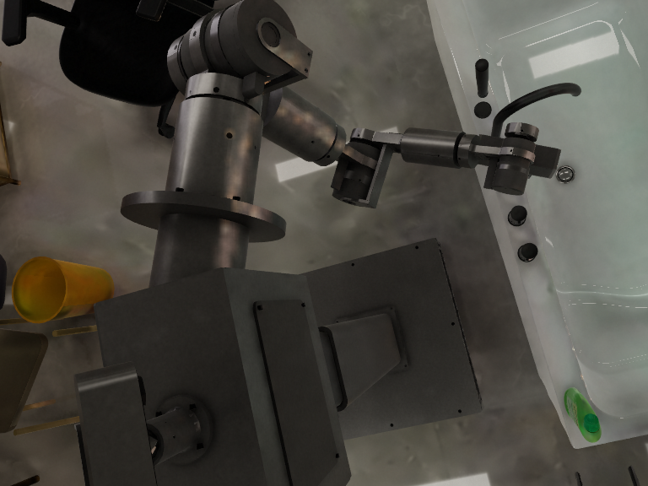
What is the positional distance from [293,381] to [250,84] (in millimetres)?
400

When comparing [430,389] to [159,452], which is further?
[430,389]

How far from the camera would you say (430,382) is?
1503 mm

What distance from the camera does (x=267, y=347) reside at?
2.097 ft

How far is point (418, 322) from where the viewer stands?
1.530 meters

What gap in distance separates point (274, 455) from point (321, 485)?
0.467 ft

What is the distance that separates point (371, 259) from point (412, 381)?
37.7cm

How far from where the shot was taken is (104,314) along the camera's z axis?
2.077 ft

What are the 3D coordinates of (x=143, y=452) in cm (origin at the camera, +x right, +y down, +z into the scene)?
(-14.0, 16.3, 42.0)

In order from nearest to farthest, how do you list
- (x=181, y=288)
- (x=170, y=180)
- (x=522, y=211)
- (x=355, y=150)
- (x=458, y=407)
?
(x=181, y=288), (x=170, y=180), (x=355, y=150), (x=522, y=211), (x=458, y=407)

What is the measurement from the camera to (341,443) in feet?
2.662

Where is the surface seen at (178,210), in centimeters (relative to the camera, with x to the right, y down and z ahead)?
(-18.0, -4.0, 66.8)

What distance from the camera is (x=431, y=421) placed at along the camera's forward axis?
1.493 metres

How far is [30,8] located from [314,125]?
1.286 m

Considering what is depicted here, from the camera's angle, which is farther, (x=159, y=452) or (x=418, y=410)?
(x=418, y=410)

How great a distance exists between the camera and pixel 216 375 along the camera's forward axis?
585mm

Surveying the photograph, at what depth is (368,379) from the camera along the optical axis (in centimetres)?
110.4
